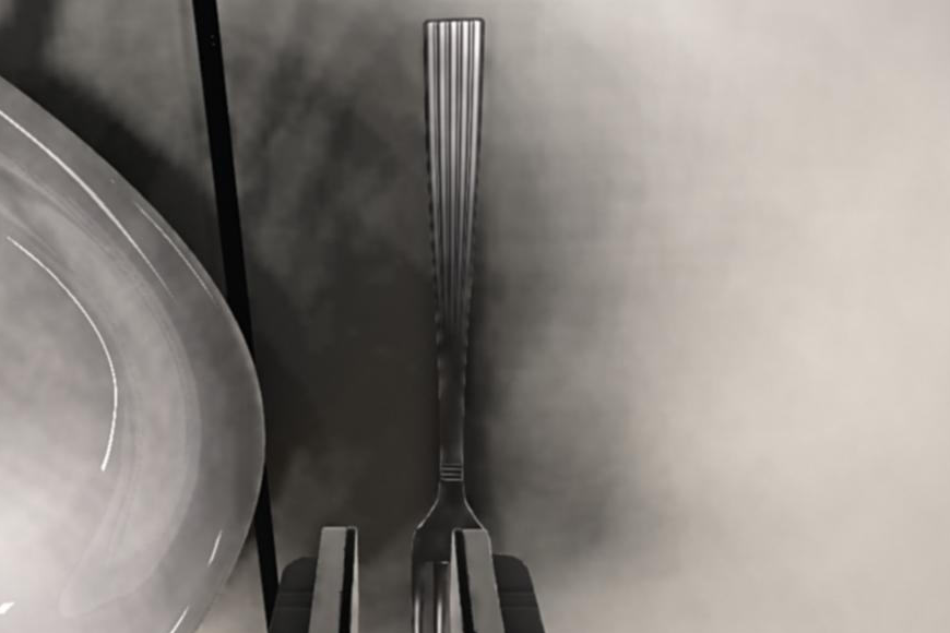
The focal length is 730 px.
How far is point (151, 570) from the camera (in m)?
0.202
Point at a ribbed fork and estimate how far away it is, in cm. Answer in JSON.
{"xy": [449, 233], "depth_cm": 18.5}
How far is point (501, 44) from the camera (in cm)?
16.9
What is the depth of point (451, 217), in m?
0.183
